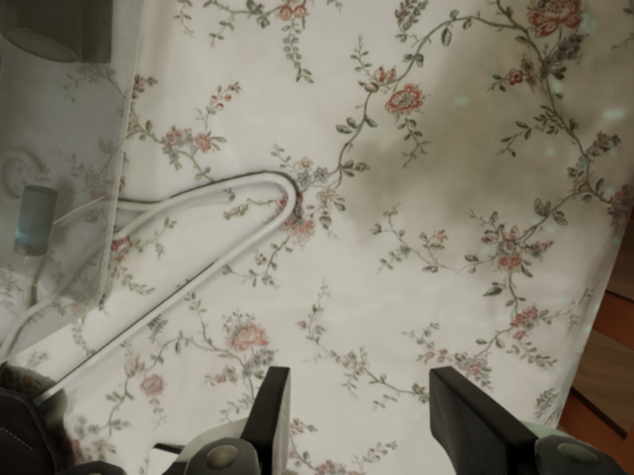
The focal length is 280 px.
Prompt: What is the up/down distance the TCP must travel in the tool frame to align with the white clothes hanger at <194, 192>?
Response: Jog 9.7 centimetres up.

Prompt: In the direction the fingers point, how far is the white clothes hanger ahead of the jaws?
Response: It's 13.8 centimetres.

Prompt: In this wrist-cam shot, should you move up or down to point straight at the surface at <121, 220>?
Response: Camera frame says up.

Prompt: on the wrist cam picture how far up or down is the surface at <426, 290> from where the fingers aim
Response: 1.6 centimetres up in the wrist view.

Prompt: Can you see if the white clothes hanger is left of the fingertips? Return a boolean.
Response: True

